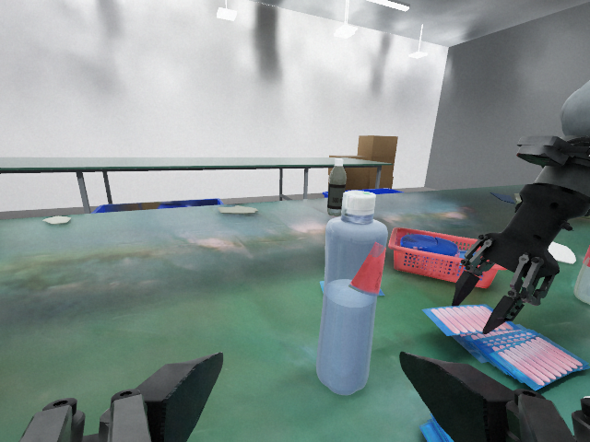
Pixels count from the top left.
Of the translucent bottle seen at (341, 304) and point (533, 363), the manipulator's fingertips sit nearer to the translucent bottle seen at (341, 304).
Of point (518, 206) and point (515, 292), the manipulator's fingertips sit nearer to point (515, 292).
